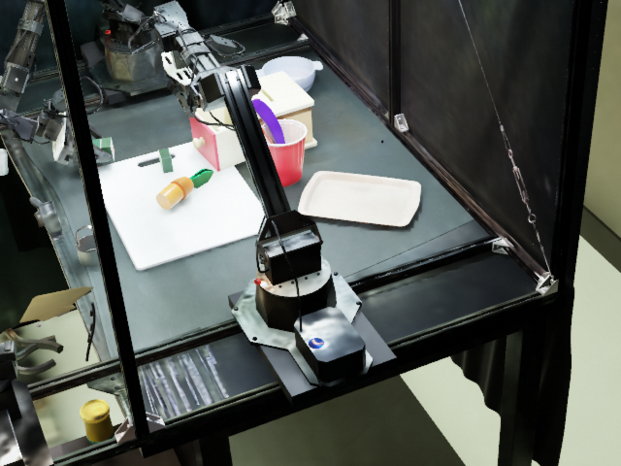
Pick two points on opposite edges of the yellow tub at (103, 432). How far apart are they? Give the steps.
Real size ≈ 4.4 cm
Edge pixels: (84, 424), (109, 417)
Apparent size = √((109 − 84)² + (424 − 417)²) = 26 px
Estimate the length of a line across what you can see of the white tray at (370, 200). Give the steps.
Real size ≈ 23.1 cm
Edge pixels: (302, 191), (418, 205)
Apparent size = √((418 − 302)² + (205 − 191)²) = 117 px
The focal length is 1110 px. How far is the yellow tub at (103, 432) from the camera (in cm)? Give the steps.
Distance from the camera = focal length × real size / apparent size = 1110 × 4.4 / 26 = 187.8 cm
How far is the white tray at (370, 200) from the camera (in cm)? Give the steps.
Distance from the camera = focal length × real size / apparent size = 1110 × 23.1 / 117 = 219.2 cm
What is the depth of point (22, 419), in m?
1.72
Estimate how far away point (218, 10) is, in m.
2.73
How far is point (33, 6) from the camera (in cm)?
219.6
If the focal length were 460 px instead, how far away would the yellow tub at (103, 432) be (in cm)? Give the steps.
Distance from the camera = focal length × real size / apparent size = 460 × 4.4 / 26 = 77.8 cm
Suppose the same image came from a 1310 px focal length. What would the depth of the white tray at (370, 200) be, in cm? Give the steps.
Distance from the camera = focal length × real size / apparent size = 1310 × 23.1 / 117 = 258.6 cm
